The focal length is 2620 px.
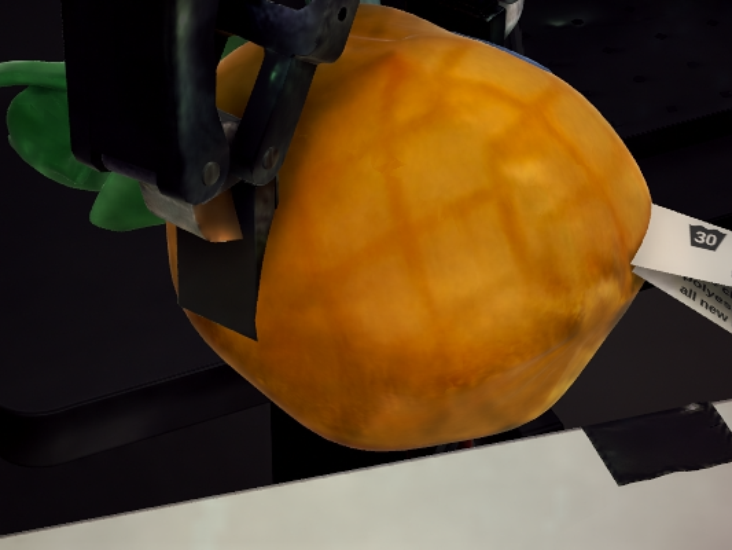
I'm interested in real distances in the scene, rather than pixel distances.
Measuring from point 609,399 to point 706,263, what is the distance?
168.6 cm

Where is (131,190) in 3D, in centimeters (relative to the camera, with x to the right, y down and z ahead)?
(-5.1, -1.8, 56.8)

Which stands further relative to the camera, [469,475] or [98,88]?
[469,475]

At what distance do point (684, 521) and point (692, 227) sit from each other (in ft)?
1.252

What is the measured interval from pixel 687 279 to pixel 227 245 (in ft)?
0.310

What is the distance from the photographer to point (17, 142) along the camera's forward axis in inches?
23.76

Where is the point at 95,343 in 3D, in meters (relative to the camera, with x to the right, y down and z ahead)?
(-0.098, 0.025, 0.948)

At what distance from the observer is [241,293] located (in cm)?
51.0

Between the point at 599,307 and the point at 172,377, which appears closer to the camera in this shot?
the point at 599,307

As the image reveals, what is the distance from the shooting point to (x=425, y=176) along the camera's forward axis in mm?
491

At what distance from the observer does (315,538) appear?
0.891m

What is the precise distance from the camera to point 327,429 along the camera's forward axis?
1.724ft

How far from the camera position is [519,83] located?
1.659 feet

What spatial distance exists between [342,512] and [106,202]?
1.146ft

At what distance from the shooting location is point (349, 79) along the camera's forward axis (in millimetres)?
504

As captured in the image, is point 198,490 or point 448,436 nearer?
point 448,436

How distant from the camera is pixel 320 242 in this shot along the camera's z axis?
496 millimetres
